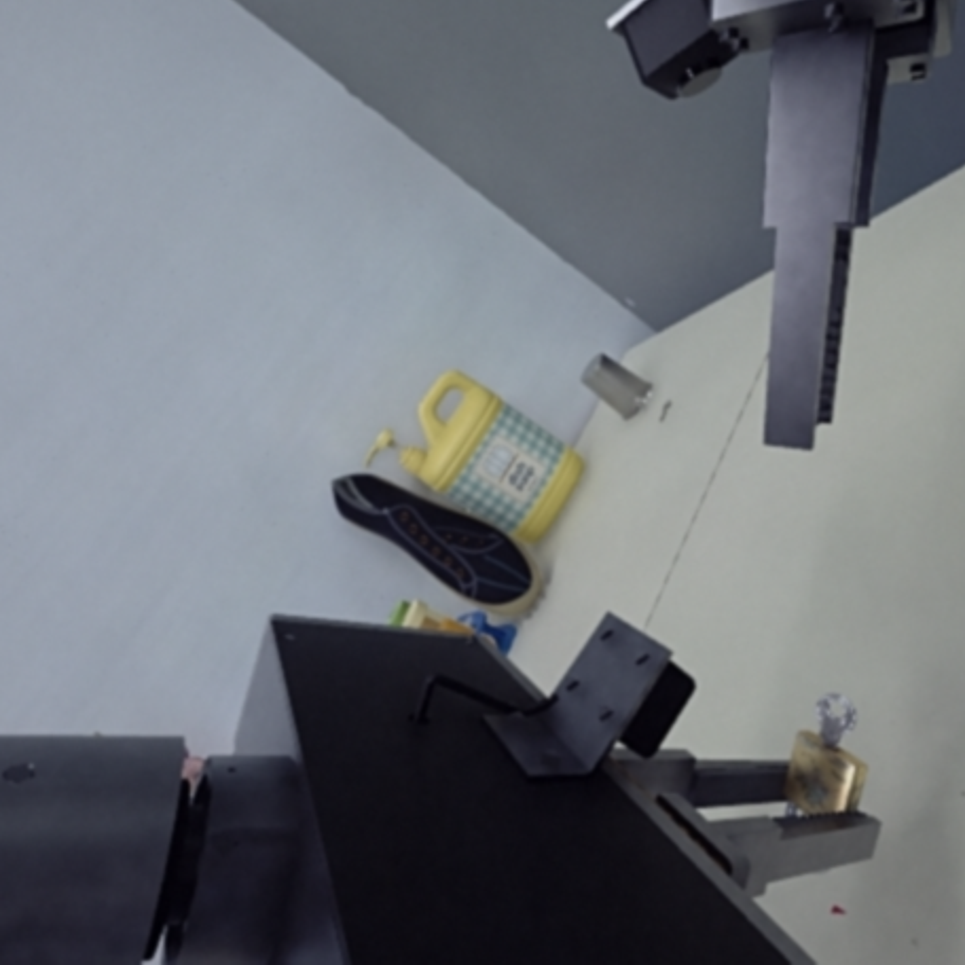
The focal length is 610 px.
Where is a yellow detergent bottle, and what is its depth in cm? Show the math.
Position in the image: (466, 453)
Opposite edges: (419, 413), (564, 504)
Size in the image = sqrt((564 - 419)^2 + (504 - 413)^2) = 171 px
True size ≈ 22.3 cm
Distance from the camera = focal length * true size / size in the image = 610 * 22.3 / 171 = 79.5 cm
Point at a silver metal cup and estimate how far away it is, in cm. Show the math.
Position in the image: (631, 398)
Opposite edges: (588, 362), (642, 406)
Size in the image = sqrt((642 - 588)^2 + (406 - 362)^2) = 70 px
True size ≈ 9.1 cm
Distance from the camera = focal length * true size / size in the image = 610 * 9.1 / 70 = 79.3 cm
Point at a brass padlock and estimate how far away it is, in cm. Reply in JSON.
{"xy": [815, 758], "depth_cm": 21.2}
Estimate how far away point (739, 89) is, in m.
0.953
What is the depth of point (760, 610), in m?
0.397
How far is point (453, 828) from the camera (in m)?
0.113
